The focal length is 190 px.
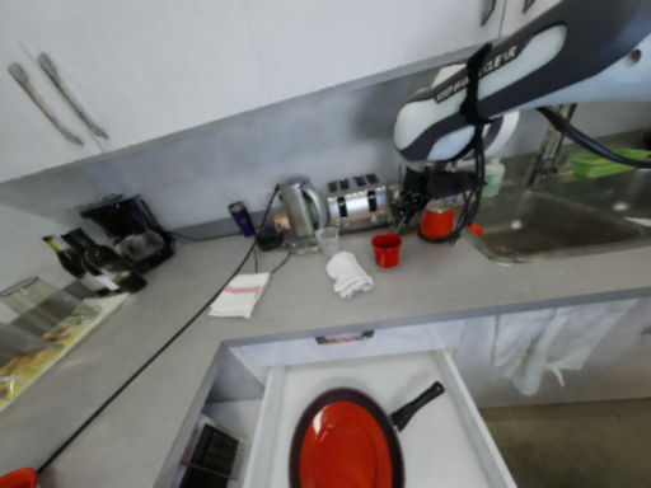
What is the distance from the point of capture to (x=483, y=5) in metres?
0.399

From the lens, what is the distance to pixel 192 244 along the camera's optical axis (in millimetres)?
1120

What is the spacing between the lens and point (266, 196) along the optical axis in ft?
3.019

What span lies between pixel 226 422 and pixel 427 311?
0.845m

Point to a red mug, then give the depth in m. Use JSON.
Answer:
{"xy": [392, 244], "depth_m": 0.646}

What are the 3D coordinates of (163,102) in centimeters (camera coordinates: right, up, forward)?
(-41.7, 36.4, 49.5)

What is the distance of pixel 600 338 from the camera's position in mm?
556

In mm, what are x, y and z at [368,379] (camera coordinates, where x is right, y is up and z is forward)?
(156, -497, 707)

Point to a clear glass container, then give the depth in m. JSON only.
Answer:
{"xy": [56, 304], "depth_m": 0.645}

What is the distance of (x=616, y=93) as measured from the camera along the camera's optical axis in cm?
14.4

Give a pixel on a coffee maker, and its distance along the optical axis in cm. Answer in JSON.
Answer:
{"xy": [132, 243], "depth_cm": 91.6}

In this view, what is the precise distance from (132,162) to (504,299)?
1497mm

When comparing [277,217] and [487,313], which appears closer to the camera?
[487,313]

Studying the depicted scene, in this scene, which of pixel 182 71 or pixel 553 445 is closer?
pixel 182 71

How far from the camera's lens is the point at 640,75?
12.9 cm

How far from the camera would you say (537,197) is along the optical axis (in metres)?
0.789

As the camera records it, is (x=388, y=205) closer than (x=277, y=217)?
Yes

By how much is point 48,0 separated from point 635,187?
1898mm

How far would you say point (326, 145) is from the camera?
2.838ft

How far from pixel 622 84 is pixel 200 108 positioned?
2.272ft

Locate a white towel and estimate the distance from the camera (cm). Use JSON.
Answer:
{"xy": [354, 276], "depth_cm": 56.9}
